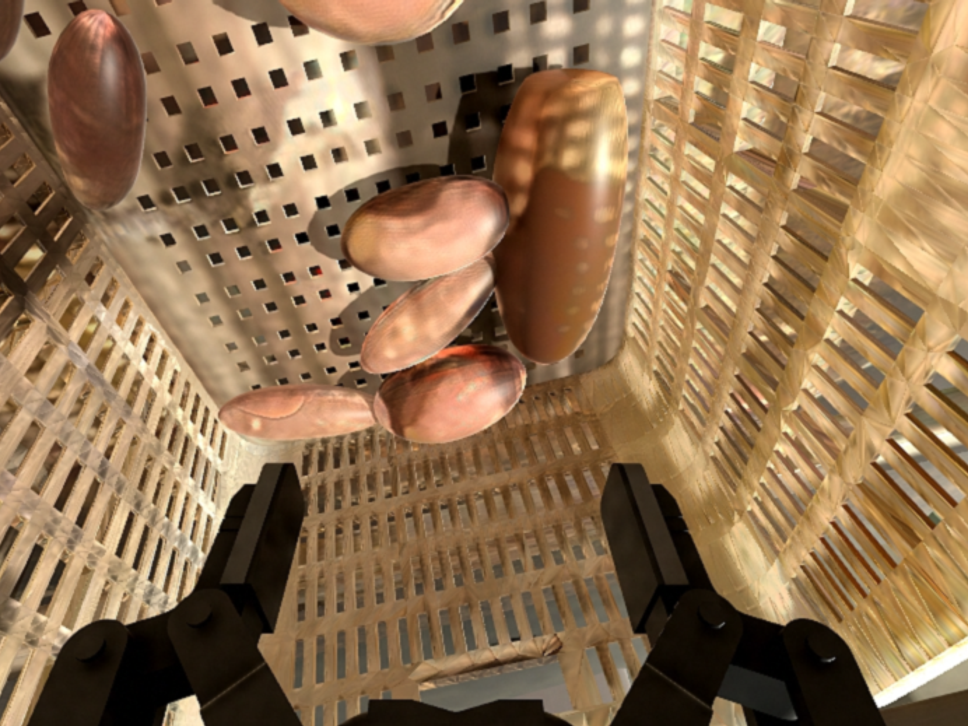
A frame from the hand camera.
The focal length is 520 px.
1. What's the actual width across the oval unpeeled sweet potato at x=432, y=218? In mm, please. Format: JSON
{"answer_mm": 52}
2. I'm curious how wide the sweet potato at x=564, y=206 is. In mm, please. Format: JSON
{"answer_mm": 62}
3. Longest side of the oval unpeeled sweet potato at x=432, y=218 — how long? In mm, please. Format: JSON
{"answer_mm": 99}
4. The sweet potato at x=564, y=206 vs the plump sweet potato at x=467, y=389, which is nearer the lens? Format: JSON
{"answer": "sweet potato"}
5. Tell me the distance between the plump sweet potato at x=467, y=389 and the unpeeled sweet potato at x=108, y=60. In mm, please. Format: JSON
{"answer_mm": 252}
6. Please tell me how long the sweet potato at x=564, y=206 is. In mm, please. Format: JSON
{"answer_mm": 169}
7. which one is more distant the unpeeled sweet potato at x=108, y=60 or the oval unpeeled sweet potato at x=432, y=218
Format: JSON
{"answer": "oval unpeeled sweet potato"}
